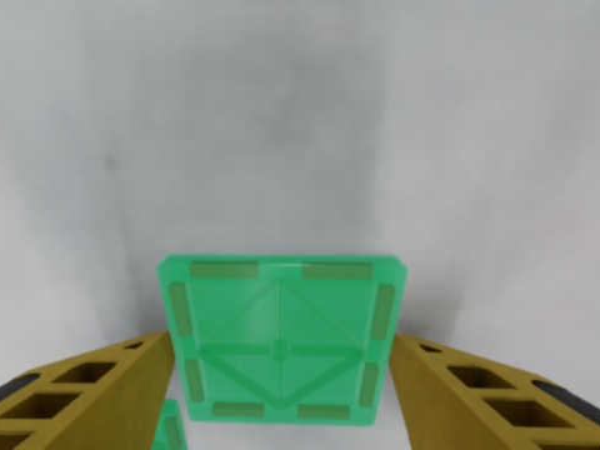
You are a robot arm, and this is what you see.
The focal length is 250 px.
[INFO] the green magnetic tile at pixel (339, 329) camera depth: 83 mm
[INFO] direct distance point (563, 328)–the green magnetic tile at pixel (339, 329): 83 mm
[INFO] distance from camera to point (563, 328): 101 mm
